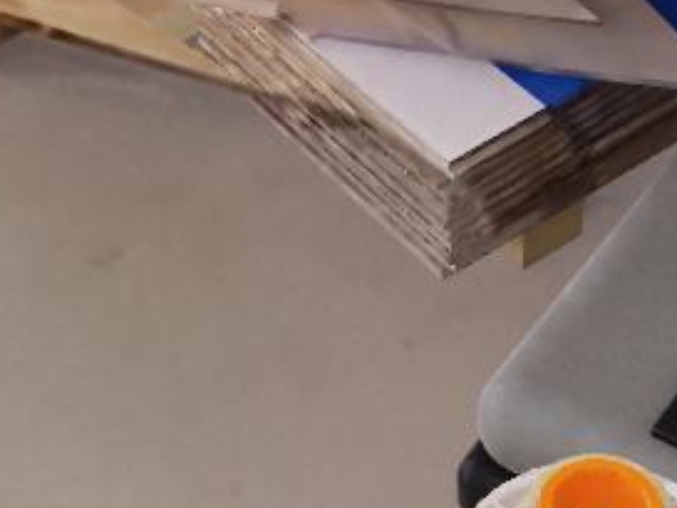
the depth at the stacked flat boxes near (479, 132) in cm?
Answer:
157
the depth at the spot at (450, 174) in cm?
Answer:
156
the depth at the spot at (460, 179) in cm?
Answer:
158
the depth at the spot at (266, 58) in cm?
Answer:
174
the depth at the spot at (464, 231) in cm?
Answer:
162
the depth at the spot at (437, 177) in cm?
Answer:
157
